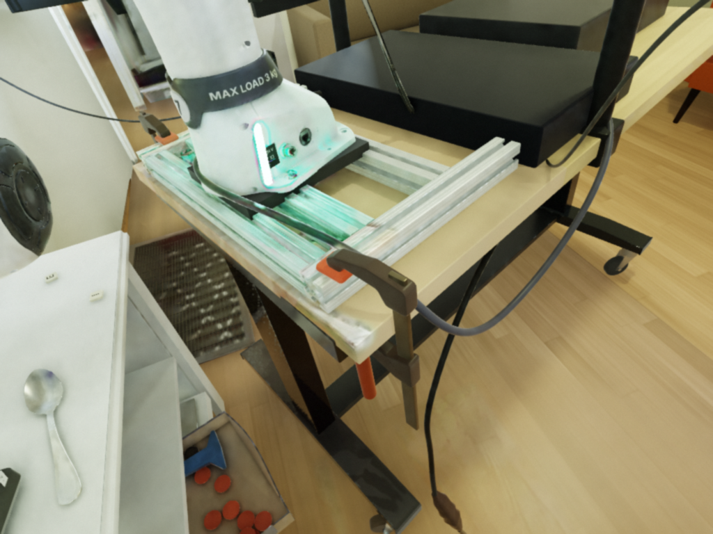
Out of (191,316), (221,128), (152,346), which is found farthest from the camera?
(191,316)

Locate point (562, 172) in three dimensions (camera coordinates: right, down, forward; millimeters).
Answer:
(275, -126, 550)

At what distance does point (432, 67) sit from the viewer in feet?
2.412

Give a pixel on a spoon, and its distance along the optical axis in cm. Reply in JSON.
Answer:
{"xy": [40, 395], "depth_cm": 52.0}

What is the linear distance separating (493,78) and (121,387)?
27.78 inches

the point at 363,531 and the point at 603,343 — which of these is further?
the point at 603,343

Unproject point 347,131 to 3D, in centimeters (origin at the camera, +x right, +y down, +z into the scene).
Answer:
(-1.3, -19.7, 59.8)

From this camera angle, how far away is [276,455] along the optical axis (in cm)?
106.6

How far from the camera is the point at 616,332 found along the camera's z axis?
3.943 feet

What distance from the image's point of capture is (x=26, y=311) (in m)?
0.650

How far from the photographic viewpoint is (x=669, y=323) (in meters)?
1.199

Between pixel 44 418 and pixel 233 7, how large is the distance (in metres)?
0.520

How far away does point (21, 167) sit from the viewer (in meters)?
0.248

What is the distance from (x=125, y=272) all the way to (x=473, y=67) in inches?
27.23

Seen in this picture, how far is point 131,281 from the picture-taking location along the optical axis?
80.1 centimetres

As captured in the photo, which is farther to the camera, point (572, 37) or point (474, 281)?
point (572, 37)

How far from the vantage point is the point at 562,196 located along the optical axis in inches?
53.19

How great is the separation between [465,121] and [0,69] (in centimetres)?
156.5
